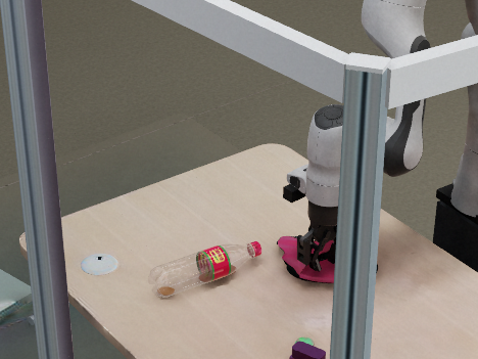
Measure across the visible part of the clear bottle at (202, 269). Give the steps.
Real size ≈ 6.4 cm
Endpoints: (196, 252), (207, 283)
Size in the image = √((207 - 196)² + (283 - 252)²) = 33 px
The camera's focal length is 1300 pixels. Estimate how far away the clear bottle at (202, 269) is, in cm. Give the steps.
Distance = focal length × real size / size in the image = 1300 × 6.4 / 33 = 252.1 cm
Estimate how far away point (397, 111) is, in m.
2.38
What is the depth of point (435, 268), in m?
2.61
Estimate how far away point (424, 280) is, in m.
2.57
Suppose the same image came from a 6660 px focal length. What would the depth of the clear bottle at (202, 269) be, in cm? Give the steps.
Distance = focal length × real size / size in the image = 6660 × 6.4 / 33 = 1291.6 cm
